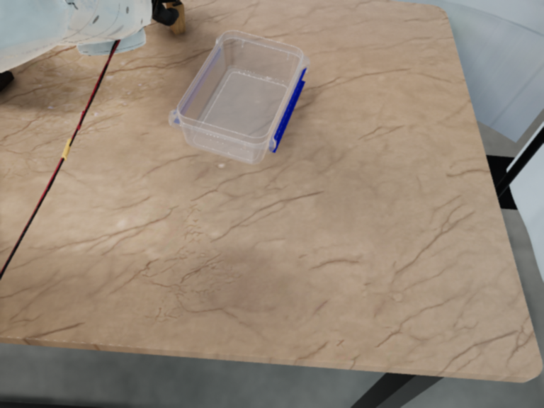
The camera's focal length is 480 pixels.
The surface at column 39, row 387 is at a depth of 46.0 inches.
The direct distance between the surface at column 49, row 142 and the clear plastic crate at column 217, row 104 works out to 9.3 inches.
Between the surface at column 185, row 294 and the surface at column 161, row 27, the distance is 19.0 inches.
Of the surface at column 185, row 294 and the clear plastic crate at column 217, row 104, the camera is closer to the surface at column 185, row 294.
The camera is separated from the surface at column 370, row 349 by 20.5 inches.
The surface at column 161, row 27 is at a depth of 31.5 inches.
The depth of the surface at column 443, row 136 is 27.9 inches.
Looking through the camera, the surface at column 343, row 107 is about 28.6 inches away.
